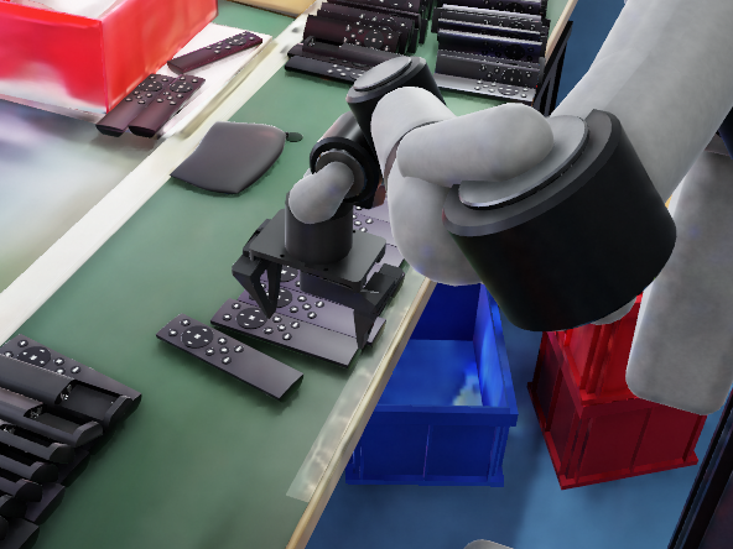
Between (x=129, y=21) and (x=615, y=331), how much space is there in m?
0.960

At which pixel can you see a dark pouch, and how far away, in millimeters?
(247,160), 1283 millimeters

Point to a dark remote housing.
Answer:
(282, 330)

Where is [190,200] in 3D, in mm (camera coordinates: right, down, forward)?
(-234, -98, 1237)

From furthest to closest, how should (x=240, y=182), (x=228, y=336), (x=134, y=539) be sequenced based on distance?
(x=240, y=182) → (x=228, y=336) → (x=134, y=539)

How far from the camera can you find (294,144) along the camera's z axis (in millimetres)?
1359

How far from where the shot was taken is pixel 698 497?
103.5 cm

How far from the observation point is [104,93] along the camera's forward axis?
1.349m

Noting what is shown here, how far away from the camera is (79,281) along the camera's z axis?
110.2 cm

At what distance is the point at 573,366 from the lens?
1811 millimetres

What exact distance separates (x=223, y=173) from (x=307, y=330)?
332mm

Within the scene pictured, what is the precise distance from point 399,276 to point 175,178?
56.8 cm

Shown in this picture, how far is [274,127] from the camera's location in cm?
135.9

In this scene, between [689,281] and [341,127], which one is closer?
[341,127]

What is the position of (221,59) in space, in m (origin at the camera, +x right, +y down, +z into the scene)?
(-0.236, -0.349, 1.510)

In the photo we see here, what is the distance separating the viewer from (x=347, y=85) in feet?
4.932

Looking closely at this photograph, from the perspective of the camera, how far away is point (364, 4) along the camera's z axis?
1.596 metres

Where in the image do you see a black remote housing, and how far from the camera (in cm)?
(87, 397), 93.2 cm

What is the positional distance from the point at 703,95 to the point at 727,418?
66.2cm

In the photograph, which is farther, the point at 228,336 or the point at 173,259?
the point at 173,259
